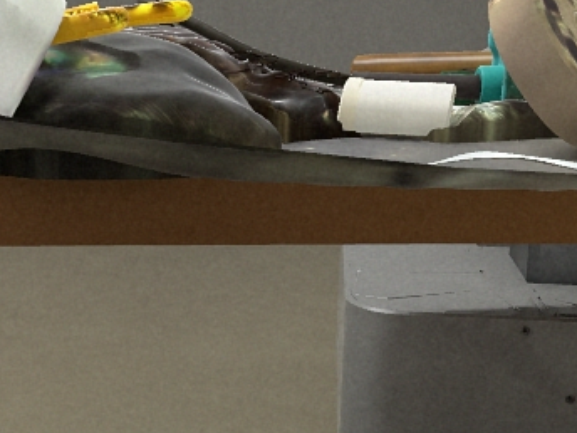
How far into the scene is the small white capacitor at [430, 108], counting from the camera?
around 52.8 cm
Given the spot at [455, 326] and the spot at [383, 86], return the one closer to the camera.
the spot at [383, 86]
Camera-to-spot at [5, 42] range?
around 40.2 cm
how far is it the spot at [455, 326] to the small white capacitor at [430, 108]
around 45.9 cm
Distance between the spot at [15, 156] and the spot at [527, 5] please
around 25.0 cm
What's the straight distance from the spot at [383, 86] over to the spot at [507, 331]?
around 47.4 cm
